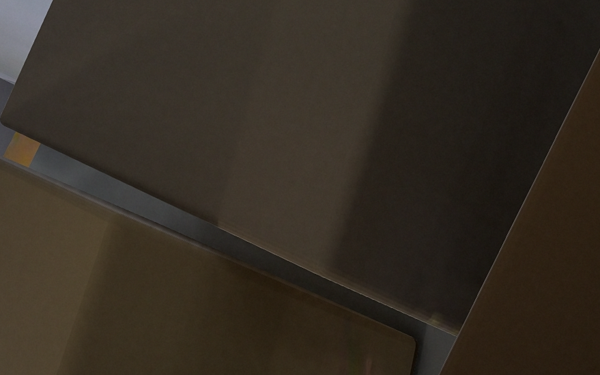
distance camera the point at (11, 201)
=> about 244 millimeters
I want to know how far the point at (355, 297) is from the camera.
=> about 377 millimeters
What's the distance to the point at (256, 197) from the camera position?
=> about 223 millimeters
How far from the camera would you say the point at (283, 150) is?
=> about 224 millimeters
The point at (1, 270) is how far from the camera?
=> about 230 millimeters
